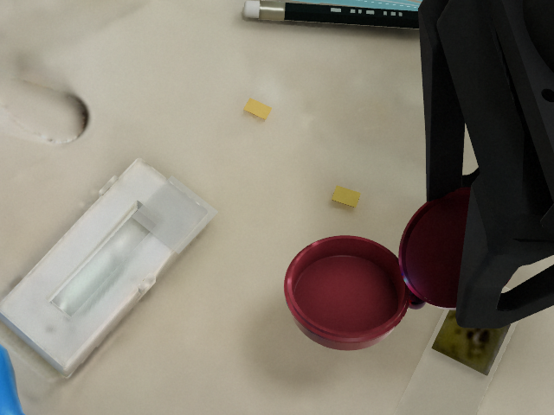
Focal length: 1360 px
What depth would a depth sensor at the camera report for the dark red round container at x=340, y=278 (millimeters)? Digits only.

420

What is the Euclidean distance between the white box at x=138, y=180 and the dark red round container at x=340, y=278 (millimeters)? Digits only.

104

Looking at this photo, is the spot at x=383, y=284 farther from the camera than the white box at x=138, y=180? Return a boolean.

false

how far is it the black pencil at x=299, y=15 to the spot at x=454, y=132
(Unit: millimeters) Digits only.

164

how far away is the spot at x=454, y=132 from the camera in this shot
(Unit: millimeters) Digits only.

382

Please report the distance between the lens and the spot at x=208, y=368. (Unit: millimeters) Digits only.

477

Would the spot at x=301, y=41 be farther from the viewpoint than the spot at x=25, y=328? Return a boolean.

true

